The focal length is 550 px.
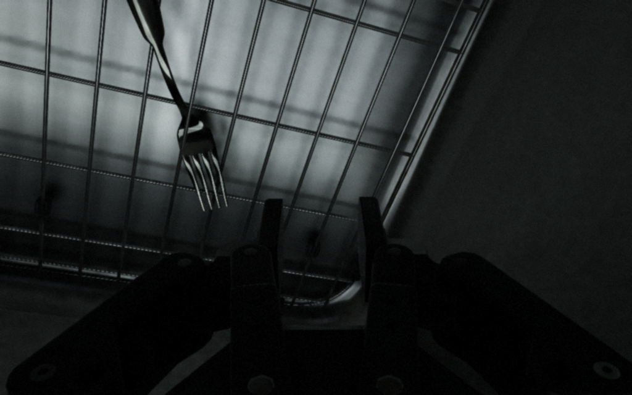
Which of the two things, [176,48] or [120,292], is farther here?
[176,48]

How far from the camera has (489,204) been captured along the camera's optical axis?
1.050 ft

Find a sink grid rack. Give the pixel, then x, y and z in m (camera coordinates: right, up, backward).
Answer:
[355, 273], at (0.031, -0.060, -0.428)

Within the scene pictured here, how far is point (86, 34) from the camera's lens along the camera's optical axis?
0.322 metres

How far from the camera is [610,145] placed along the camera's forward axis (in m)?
0.243

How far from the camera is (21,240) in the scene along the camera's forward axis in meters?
0.395

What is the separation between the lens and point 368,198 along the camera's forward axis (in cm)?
19.7

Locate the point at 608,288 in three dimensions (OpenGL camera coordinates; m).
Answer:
(0.124, -0.039, -0.232)

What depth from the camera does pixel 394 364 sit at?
0.112 m

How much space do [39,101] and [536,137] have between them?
0.296 meters

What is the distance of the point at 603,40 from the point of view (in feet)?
0.839

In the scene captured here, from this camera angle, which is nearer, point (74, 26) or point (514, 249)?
point (514, 249)

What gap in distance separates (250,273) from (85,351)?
4.6 cm

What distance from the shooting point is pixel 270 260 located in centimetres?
15.6

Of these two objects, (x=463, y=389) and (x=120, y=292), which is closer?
(x=463, y=389)

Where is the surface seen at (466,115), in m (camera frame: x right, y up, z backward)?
(0.099, 0.054, -0.357)

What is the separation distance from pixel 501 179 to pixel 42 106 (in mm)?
284

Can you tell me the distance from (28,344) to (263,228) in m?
0.278

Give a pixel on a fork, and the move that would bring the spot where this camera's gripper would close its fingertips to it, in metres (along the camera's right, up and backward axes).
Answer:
(147,24), offset (-0.092, 0.101, -0.087)
